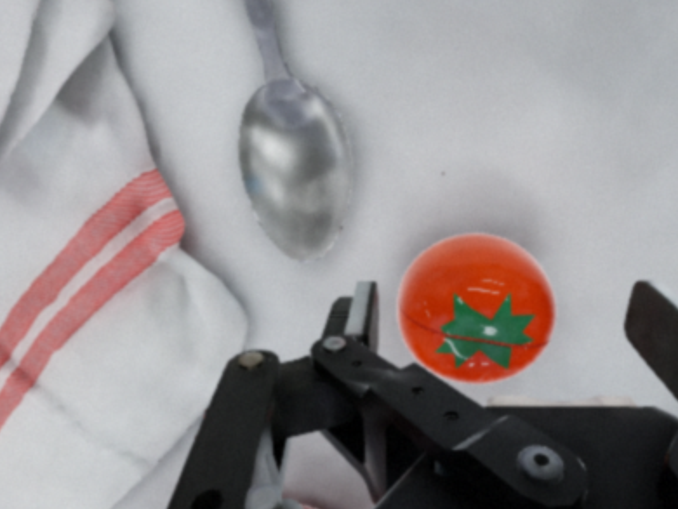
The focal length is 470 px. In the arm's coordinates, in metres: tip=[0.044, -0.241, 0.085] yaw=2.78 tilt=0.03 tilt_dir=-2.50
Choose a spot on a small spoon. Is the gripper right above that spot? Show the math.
Small spoon: at (294, 134)
Spot straight below the gripper: (481, 257)
Gap right in the picture ≈ -0.073 m
Gap up in the picture ≈ 0.049 m
Picture right, in the arm's axes = (cos(yaw), sin(yaw)) = (cos(2.78), sin(2.78)) = (-0.935, 0.354)
Picture up, in the arm's axes = (-sin(yaw), cos(yaw)) = (-0.354, -0.935)
Move = gap right × picture right + gap up × picture up = -0.073 × (-0.935, 0.354) + 0.049 × (-0.354, -0.935) = (0.051, -0.072) m
New position = tip + move = (0.044, -0.241) + (0.051, -0.072) = (0.095, -0.313) m
Distance to move = √(0.051² + (-0.072)²) = 0.088 m
Lined up (within 0.02 m)? 0.088 ≥ 0.02, so no
